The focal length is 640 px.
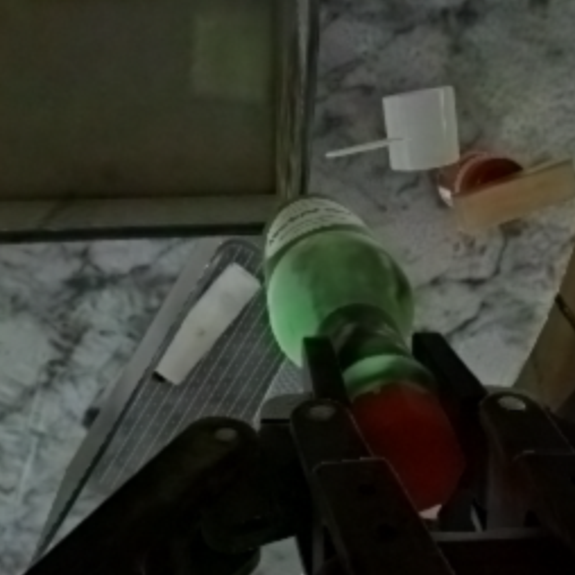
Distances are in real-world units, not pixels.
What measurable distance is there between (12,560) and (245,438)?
0.484m

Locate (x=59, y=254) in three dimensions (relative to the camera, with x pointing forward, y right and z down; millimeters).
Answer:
(442, -161, -24)

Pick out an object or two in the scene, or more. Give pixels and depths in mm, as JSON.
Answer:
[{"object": "green bottle", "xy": [349, 288], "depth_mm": 191}, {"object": "plastic scoop", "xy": [419, 125], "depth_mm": 406}]

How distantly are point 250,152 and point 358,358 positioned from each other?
30.6cm

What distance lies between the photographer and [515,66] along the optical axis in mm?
447

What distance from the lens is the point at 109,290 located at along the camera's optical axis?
455 mm

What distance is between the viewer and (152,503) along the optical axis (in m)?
0.097

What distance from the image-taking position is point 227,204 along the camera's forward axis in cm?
41.1

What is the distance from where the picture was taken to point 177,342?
453 millimetres

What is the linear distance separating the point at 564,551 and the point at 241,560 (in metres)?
0.056

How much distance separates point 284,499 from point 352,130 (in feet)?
1.180

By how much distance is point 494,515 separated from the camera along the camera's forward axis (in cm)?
11.8

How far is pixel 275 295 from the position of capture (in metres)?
0.209

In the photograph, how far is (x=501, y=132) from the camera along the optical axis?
46.0cm

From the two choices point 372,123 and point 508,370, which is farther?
point 508,370

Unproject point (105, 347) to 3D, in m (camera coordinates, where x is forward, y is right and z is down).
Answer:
(0.467, -0.135, 0.043)
